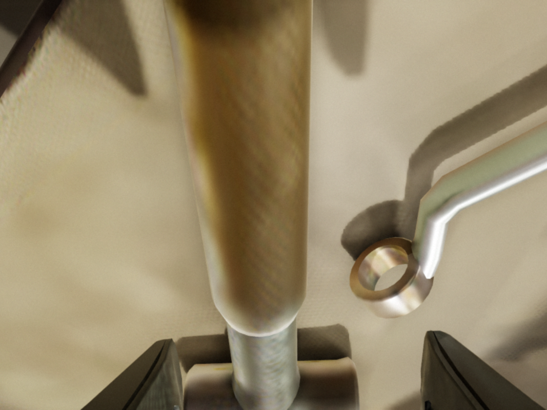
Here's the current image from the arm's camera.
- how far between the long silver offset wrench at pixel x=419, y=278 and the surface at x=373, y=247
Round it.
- approx 2 cm
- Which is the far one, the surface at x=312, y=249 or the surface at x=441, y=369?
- The surface at x=312, y=249, I'd say.
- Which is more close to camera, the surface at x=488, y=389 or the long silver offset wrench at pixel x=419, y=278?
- The surface at x=488, y=389 is closer.
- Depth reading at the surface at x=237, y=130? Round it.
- Maybe 10 cm.
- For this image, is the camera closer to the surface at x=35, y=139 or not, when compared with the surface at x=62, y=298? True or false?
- True.
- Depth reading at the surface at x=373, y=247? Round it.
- The surface at x=373, y=247 sits about 16 cm away.
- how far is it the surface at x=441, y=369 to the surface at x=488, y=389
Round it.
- About 1 cm.
